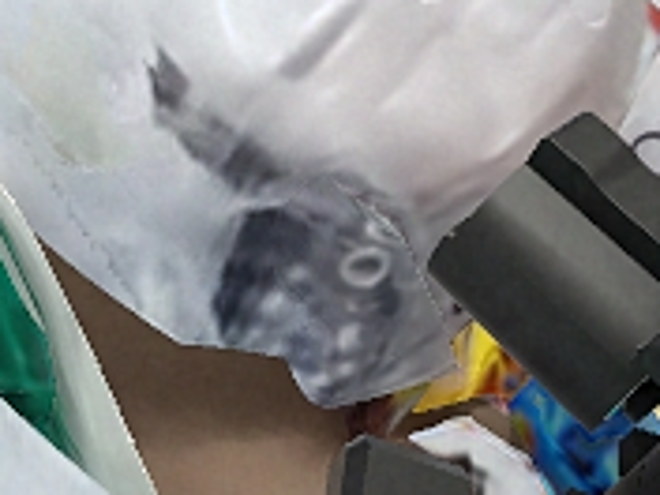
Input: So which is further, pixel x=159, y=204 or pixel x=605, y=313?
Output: pixel x=159, y=204
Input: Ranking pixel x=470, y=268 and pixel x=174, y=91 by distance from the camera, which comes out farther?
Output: pixel x=174, y=91
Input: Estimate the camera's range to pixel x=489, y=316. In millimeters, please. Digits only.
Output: 345
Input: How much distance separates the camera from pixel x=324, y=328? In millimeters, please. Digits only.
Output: 524
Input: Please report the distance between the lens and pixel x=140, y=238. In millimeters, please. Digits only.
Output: 458
